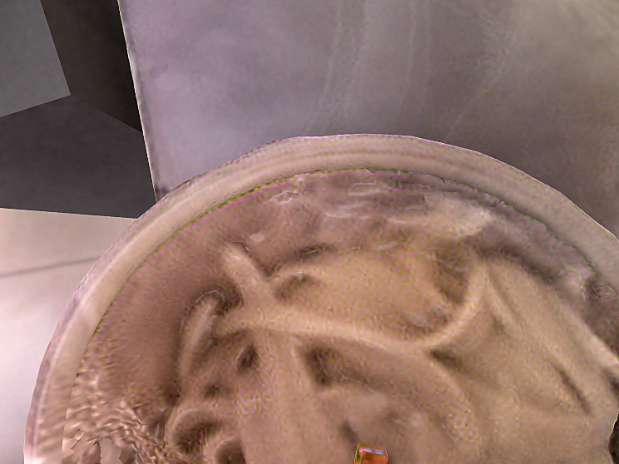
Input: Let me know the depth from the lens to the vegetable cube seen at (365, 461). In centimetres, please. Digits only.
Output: 11.5
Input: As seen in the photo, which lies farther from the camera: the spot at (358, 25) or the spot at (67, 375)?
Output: spot at (358, 25)
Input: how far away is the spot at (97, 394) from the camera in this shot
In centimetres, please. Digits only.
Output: 13.4
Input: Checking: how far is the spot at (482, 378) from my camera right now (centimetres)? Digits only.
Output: 12.2
